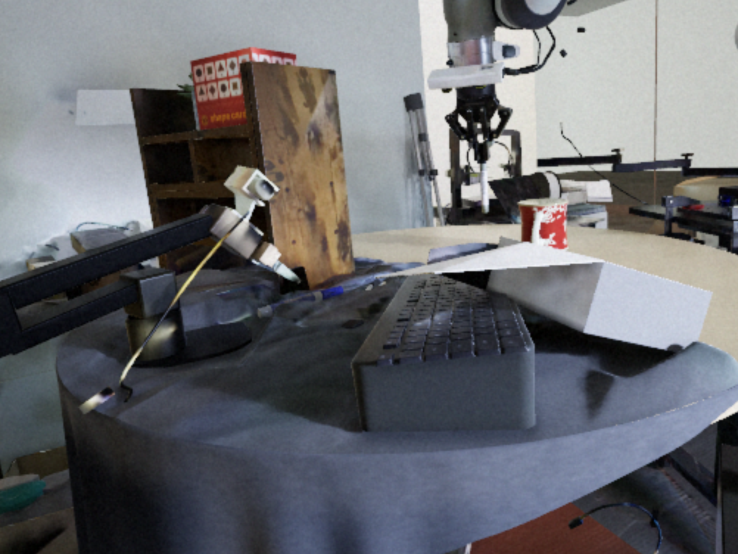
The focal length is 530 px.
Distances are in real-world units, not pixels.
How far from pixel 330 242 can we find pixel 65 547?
41.58 inches

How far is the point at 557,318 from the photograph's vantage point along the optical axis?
470mm

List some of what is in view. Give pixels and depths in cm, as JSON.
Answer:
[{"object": "dark grey keyboard", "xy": [458, 374], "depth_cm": 38.9}]

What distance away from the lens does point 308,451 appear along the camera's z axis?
40.6 cm

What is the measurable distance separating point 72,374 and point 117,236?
4.214 ft

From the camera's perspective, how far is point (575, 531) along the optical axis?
1.274 metres

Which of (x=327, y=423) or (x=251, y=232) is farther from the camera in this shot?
(x=251, y=232)

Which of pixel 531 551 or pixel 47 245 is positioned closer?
pixel 531 551

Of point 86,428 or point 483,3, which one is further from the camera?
point 483,3

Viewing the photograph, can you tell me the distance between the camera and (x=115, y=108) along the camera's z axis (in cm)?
199.4

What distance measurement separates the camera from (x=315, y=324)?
67.5 centimetres

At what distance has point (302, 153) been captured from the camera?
0.805 meters

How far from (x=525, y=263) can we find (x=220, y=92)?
589 millimetres

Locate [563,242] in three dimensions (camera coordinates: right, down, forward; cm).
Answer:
(37.0, -6.6, 97.2)

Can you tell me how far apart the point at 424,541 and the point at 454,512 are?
34mm

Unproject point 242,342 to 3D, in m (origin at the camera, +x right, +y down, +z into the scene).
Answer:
(-0.149, 0.077, 0.644)

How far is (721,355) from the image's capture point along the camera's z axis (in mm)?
442

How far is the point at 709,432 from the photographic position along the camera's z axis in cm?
158.9
